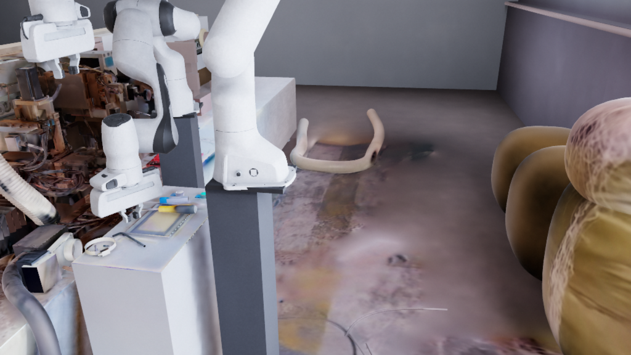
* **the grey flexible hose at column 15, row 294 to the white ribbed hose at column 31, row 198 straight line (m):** 0.4
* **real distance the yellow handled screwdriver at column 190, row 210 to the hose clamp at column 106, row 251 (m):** 0.3
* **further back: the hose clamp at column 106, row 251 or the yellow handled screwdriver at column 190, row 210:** yellow handled screwdriver
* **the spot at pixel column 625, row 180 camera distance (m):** 1.5
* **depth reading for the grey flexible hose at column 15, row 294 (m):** 1.3
